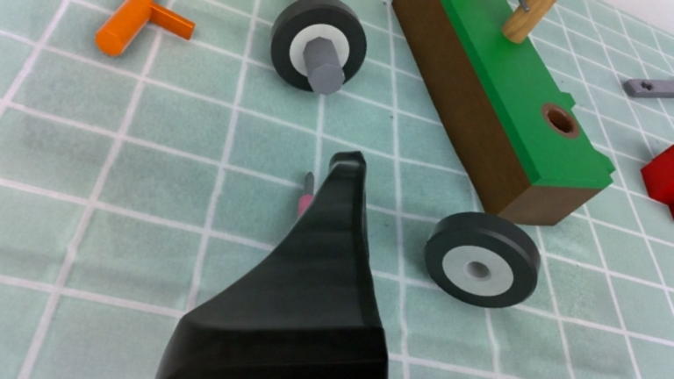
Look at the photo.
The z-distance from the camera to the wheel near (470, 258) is 24.3 cm.
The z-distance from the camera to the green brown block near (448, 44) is 34.0 cm.
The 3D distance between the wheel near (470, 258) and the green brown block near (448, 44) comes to 15.7 cm.
